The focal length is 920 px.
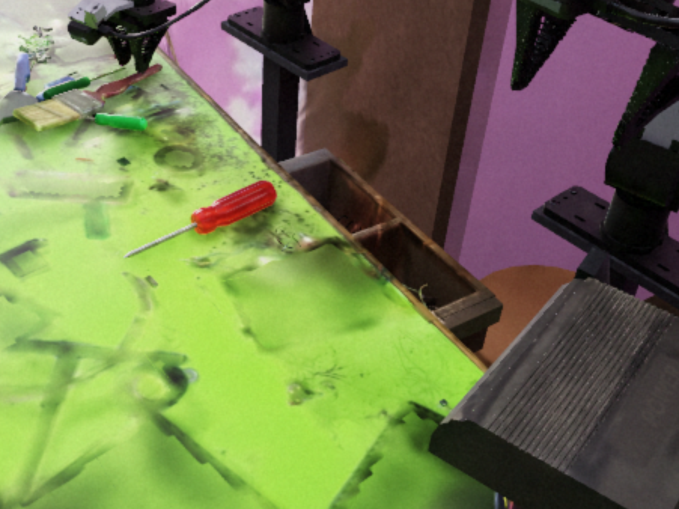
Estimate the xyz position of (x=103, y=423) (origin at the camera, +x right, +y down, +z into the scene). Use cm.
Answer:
(-21.2, 15.2, 81.8)

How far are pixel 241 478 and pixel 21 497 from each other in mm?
183

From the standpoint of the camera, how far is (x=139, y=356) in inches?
34.84

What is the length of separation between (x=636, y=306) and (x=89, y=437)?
47.0cm

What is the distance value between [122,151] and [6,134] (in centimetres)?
15.6

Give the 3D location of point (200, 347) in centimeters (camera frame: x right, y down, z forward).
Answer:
(-13.6, 9.1, 90.1)

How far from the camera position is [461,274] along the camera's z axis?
1180mm

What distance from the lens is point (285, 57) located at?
1.361m

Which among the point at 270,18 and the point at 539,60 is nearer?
the point at 539,60

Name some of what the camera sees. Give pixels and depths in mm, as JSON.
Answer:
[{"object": "red handled screwdriver", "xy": [237, 199], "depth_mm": 1039}, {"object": "paint brush", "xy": [66, 101], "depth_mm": 1185}]

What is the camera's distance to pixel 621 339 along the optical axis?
2.223 ft

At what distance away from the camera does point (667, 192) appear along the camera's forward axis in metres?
0.958

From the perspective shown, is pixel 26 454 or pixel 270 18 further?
pixel 270 18

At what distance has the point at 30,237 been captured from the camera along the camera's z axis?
3.309 ft

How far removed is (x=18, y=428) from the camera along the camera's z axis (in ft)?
2.645

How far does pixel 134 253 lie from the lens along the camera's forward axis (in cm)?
97.6

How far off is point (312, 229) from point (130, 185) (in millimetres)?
231

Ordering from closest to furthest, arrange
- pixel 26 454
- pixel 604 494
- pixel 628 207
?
pixel 604 494
pixel 26 454
pixel 628 207
